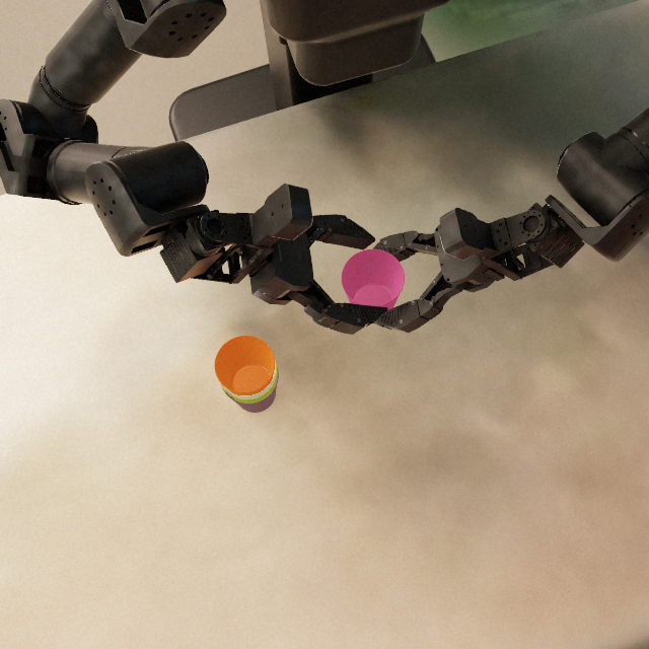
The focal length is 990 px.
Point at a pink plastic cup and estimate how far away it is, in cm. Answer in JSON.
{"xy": [367, 283], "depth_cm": 133.8}
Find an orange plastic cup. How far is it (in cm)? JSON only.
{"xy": [245, 353], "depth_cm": 136.3}
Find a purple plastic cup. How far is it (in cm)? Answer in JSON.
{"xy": [256, 409], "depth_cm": 138.8}
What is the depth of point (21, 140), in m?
1.221
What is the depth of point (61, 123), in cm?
127.0
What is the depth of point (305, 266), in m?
1.159
